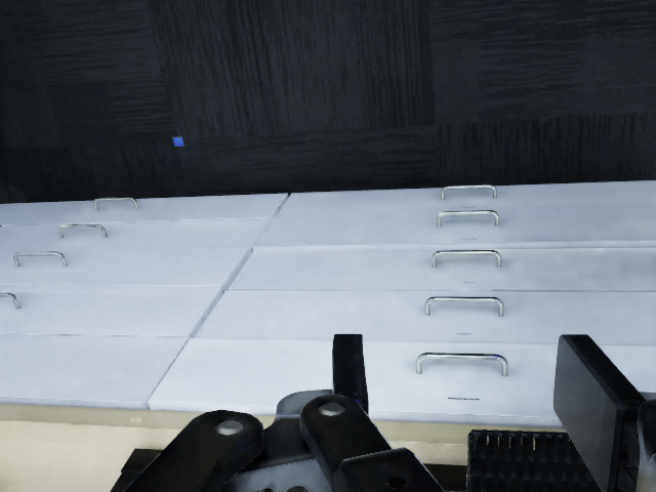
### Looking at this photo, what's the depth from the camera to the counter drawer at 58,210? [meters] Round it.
about 1.50 meters

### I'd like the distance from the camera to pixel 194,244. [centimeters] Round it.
about 124 centimeters

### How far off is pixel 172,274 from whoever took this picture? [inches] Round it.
about 44 inches

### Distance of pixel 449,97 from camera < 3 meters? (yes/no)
yes

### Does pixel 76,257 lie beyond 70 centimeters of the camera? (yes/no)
yes

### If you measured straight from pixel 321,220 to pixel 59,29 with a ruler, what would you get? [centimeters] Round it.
about 78 centimeters

